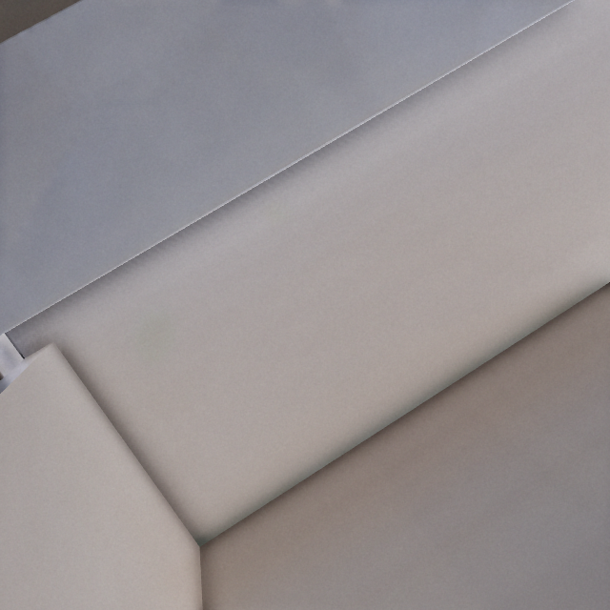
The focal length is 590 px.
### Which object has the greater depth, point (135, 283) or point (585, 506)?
point (135, 283)

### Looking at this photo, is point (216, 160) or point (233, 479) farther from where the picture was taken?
point (233, 479)

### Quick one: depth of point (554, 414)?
20.2 cm

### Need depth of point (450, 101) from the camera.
23.9 cm

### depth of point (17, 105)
19.0 cm

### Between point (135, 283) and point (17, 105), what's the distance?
7.2 cm

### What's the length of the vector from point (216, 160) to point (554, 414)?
14.5 cm

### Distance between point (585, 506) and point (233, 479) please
13.6 cm

